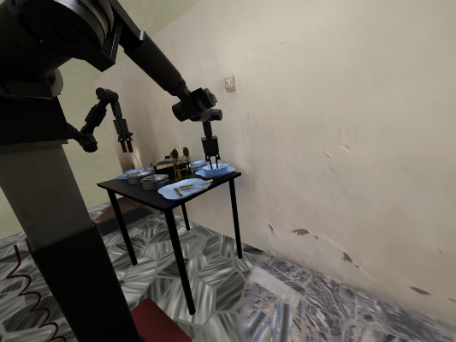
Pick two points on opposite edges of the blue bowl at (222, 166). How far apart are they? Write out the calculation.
True span ≈ 15.7 cm
Edge pixels: (202, 169), (225, 169)
Span in pixels = 225 - 202 = 23 px
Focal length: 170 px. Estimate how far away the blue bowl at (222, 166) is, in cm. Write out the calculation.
Depth = focal length · true span / span in pixels = 170 · 15.7 / 23 = 116.0 cm
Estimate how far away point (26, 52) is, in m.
0.30
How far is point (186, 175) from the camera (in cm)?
124.6
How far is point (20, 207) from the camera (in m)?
0.47
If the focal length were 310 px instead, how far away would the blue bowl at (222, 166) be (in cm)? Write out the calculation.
Depth = focal length · true span / span in pixels = 310 · 15.7 / 23 = 211.6 cm
